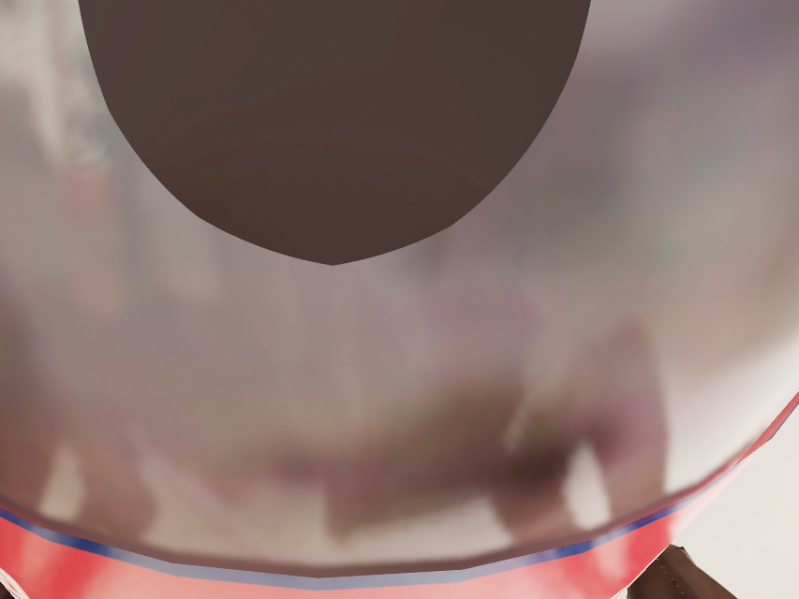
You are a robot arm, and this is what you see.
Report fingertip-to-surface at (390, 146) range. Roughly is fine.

7 cm.

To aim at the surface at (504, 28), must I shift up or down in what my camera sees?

Up.

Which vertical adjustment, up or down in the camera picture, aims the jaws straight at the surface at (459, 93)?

Up.

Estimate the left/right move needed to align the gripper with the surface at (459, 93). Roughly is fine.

Right 2 cm.

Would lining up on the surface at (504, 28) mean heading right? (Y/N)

Y.

